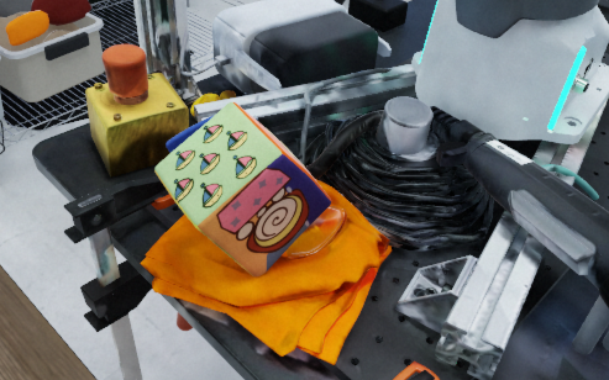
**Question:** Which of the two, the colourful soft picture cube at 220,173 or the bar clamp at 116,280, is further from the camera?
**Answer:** The bar clamp.

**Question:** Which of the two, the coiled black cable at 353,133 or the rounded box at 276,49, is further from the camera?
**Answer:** The rounded box.

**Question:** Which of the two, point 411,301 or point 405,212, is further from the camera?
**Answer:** Point 405,212.

